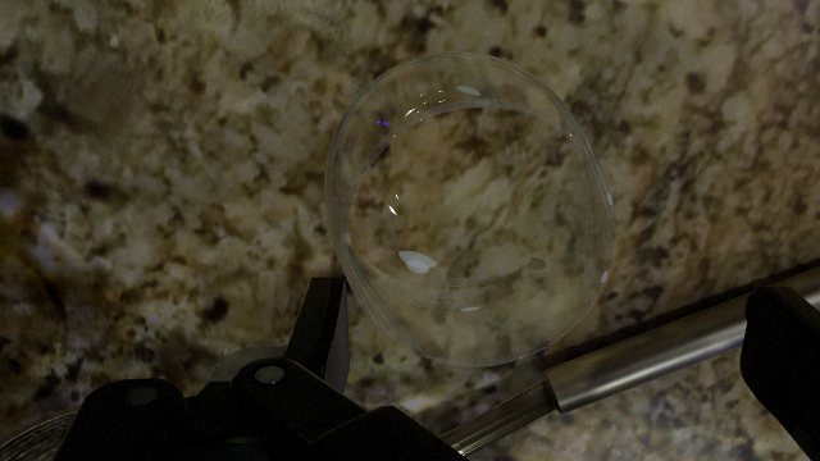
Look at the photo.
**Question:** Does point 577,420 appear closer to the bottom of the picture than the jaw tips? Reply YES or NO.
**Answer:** YES.

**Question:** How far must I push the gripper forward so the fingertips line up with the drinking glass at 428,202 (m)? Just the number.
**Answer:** 0.105

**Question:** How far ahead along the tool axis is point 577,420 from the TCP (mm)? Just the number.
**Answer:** 106

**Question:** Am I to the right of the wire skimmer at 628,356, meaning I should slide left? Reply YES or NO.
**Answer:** NO.

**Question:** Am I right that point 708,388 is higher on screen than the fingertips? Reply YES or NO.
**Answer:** NO.

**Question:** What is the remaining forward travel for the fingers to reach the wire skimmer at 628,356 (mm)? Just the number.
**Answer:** 91

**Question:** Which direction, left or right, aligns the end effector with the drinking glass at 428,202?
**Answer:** left

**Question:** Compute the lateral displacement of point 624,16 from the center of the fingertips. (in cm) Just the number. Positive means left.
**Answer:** -4.7

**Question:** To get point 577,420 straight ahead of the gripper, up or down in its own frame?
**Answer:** down

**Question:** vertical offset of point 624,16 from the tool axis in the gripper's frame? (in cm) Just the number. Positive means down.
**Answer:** -5.2

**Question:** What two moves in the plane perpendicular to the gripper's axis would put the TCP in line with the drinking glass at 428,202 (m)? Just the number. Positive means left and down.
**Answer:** 0.023, 0.013

